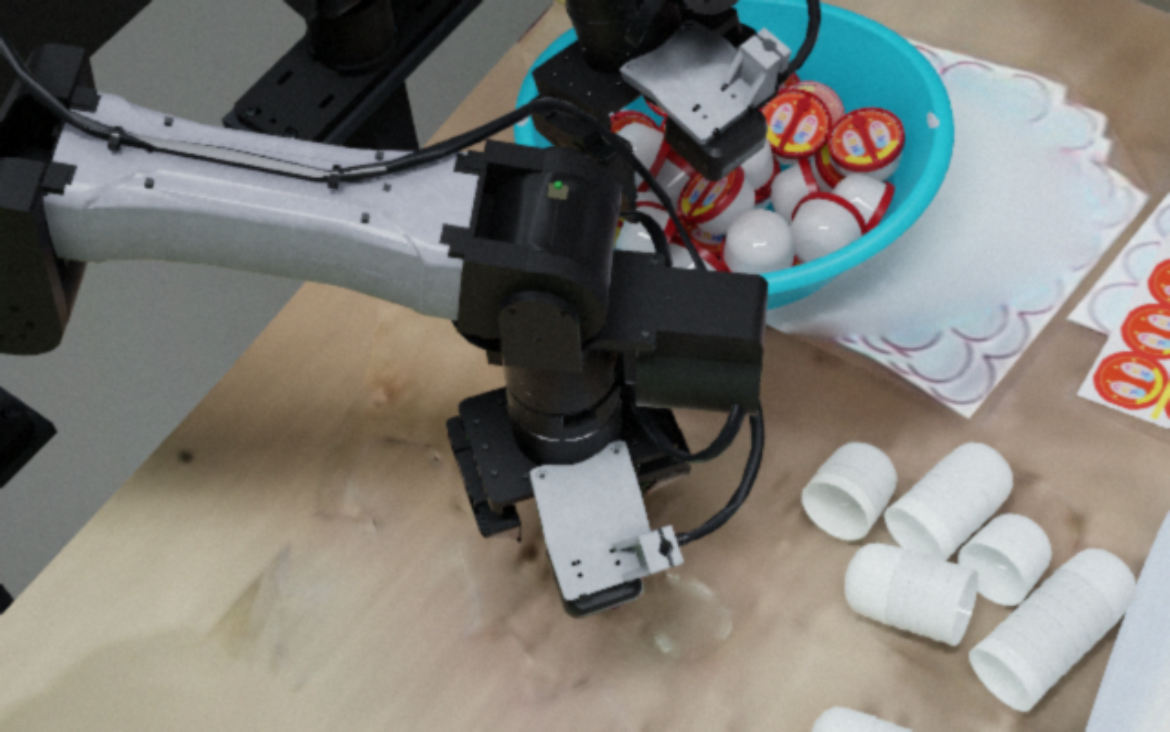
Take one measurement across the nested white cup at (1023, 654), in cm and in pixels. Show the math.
Actual size: about 4.3 cm
Endpoints: (996, 627), (1052, 684)
Apparent size = sqrt((1052 - 996)^2 + (684 - 627)^2) = 80 px
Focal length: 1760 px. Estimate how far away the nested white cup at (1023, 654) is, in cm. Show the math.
Distance = focal length * actual size / apparent size = 1760 * 4.3 / 80 = 94.6 cm
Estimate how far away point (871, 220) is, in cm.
112.5
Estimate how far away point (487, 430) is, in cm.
91.4
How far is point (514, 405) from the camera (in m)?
0.867
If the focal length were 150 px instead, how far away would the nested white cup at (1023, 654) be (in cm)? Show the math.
Distance = focal length * actual size / apparent size = 150 * 4.3 / 80 = 8.1 cm
